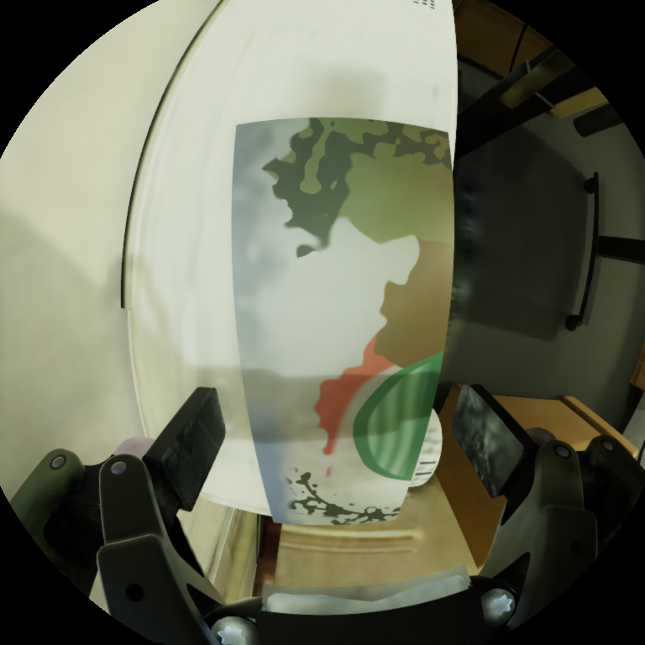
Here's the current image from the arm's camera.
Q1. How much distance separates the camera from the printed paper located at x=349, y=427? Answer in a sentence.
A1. In camera coordinates, the printed paper located at x=349, y=427 has a depth of 95 mm.

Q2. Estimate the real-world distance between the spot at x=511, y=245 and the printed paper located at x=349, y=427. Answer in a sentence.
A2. Going straight from the spot at x=511, y=245 to the printed paper located at x=349, y=427 covers 892 mm.

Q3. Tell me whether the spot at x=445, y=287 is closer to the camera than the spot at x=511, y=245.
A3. Yes.

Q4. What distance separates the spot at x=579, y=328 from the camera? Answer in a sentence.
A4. From the lens, the spot at x=579, y=328 is about 734 mm away.

